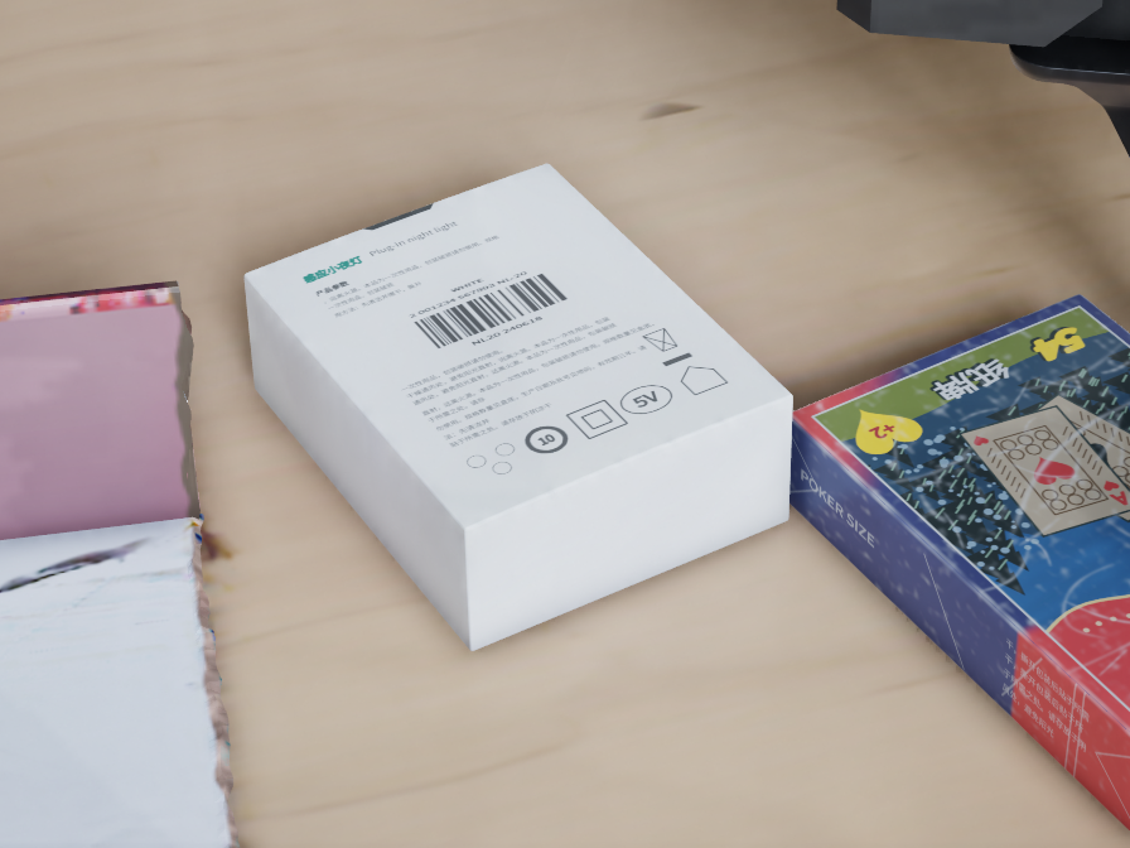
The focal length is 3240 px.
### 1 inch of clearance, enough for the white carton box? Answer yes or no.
no

